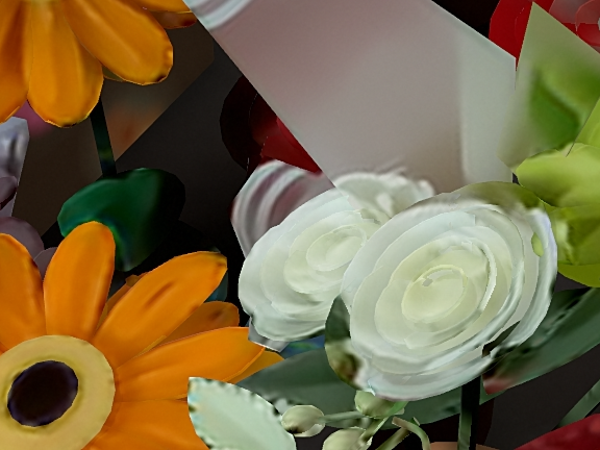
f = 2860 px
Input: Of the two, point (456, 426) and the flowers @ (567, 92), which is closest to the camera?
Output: the flowers @ (567, 92)
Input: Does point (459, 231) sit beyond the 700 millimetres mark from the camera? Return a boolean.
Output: false
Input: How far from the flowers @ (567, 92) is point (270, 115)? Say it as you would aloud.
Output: one hundred one millimetres
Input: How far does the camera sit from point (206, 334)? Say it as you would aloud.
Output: six hundred eleven millimetres
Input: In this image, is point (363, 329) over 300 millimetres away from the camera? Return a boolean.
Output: true
